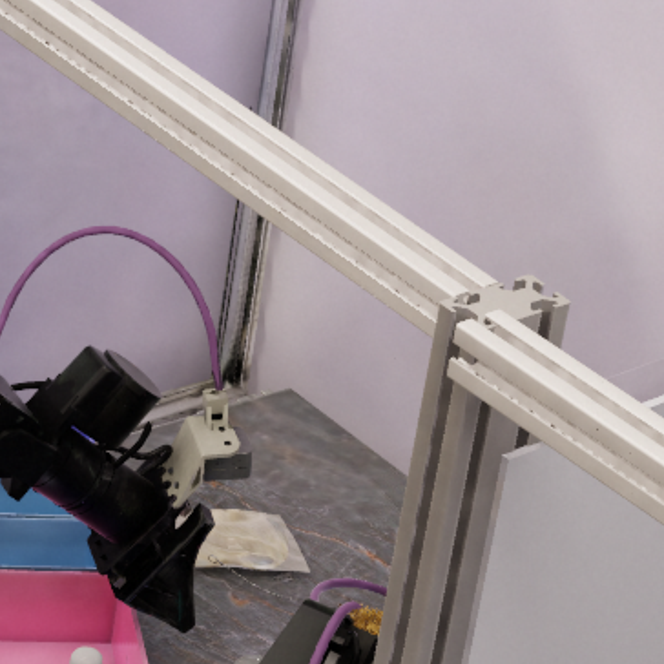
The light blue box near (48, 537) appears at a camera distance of 345 cm.
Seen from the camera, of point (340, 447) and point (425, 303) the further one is point (340, 447).
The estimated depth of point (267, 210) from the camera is 206 cm.
